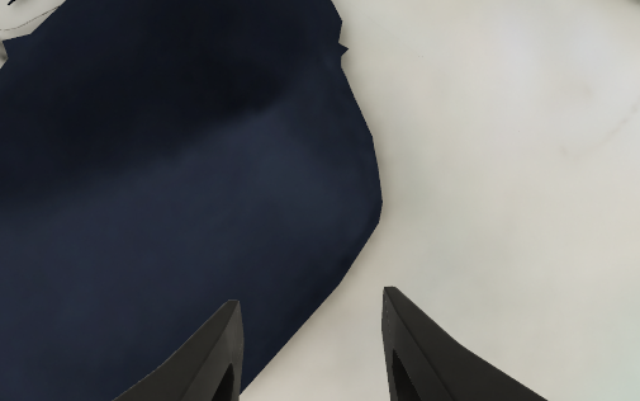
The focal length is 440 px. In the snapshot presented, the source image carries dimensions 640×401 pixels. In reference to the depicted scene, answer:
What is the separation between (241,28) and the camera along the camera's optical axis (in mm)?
168

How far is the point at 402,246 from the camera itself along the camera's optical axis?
0.195 metres

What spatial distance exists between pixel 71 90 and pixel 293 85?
0.088m

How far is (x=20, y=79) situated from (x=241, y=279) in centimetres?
12.1

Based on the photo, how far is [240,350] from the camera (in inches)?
4.37

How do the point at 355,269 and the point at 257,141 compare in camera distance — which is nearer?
the point at 257,141

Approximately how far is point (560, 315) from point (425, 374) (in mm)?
155

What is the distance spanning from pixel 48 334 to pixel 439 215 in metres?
0.171

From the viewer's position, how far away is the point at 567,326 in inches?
7.89

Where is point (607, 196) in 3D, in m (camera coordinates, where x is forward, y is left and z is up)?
(0.191, -0.123, 0.002)

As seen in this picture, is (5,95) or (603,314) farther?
(603,314)

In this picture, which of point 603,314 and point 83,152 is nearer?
point 83,152

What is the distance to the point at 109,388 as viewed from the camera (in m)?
0.190

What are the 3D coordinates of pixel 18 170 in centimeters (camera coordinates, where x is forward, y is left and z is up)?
(17.7, 12.2, 1.2)

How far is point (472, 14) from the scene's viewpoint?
18.0cm

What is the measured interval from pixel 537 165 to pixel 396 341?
0.426 feet

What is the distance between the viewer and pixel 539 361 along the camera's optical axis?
0.203 metres

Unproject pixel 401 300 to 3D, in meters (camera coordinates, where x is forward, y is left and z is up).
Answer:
(0.099, -0.018, -0.022)

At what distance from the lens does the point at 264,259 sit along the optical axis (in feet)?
0.599

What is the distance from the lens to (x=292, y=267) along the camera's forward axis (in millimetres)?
185

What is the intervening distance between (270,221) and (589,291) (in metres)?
0.143
